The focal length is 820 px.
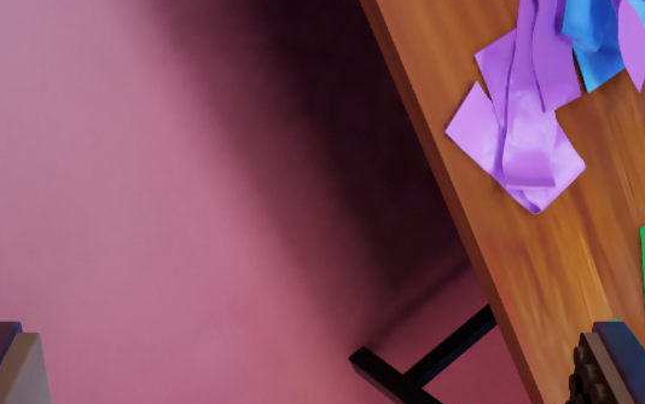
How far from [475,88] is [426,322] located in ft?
3.438

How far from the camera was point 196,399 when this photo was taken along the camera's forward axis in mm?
1452

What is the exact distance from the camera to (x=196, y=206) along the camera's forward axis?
1.369 meters

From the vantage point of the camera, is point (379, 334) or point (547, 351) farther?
point (379, 334)

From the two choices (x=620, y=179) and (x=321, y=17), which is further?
(x=321, y=17)

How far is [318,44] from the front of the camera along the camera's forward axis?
4.620 ft

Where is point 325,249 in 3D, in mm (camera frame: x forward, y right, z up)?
(1509, 5, -87)

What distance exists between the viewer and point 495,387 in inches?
70.59

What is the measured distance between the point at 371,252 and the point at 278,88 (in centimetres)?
37.1

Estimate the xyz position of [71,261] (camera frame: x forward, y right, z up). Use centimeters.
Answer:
(129.1, -39.3, -9.4)

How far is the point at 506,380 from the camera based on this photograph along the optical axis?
1.804 metres

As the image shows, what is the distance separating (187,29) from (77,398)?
62.2 centimetres

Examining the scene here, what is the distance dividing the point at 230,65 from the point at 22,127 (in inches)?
13.42

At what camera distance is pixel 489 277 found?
0.737 m

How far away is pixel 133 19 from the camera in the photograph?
1.250m

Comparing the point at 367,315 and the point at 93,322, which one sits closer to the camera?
the point at 93,322

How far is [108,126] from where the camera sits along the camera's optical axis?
4.163 ft
